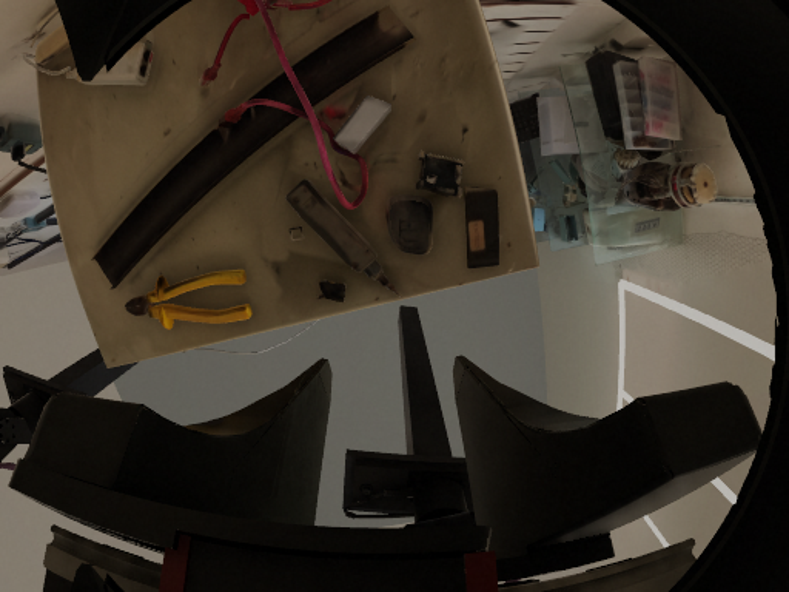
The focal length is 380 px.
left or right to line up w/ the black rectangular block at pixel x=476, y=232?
right

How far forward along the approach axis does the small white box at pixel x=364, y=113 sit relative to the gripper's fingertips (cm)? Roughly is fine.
25

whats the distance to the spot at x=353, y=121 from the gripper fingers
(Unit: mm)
252

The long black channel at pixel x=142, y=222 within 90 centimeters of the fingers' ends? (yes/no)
yes

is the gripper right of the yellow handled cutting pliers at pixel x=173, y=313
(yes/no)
yes

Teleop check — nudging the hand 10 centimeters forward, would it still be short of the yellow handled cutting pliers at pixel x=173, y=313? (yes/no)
yes

